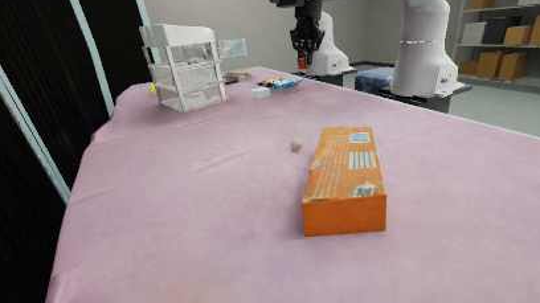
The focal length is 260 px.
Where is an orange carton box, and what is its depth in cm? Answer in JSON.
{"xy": [352, 185], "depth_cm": 28.5}
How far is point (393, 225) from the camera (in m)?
0.294
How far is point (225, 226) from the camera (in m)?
0.313
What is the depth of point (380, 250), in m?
0.263
